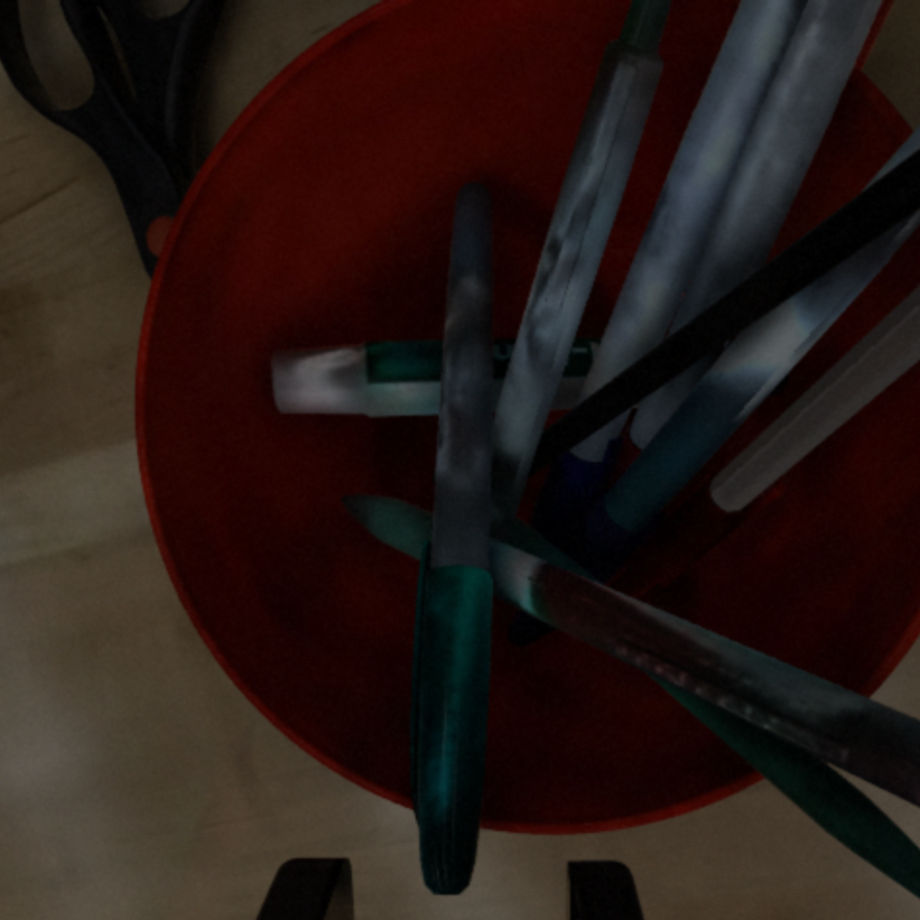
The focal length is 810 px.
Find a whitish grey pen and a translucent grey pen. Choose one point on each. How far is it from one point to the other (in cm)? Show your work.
Whitish grey pen: at (571, 258), depth ≈ 13.2 cm
Translucent grey pen: at (897, 768), depth ≈ 10.2 cm
Offset across the image ≈ 8.5 cm
Depth offset = 13.2 - 10.2 = 3.0 cm
Straight-line distance = sqrt(offset across the image^2 + depth offset^2) = sqrt(8.5^2 + 3.0^2) = 9.0 cm
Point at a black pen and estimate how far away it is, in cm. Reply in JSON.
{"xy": [861, 223], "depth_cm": 10.7}
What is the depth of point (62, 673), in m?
0.25
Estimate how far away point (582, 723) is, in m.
0.17
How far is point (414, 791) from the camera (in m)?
0.13
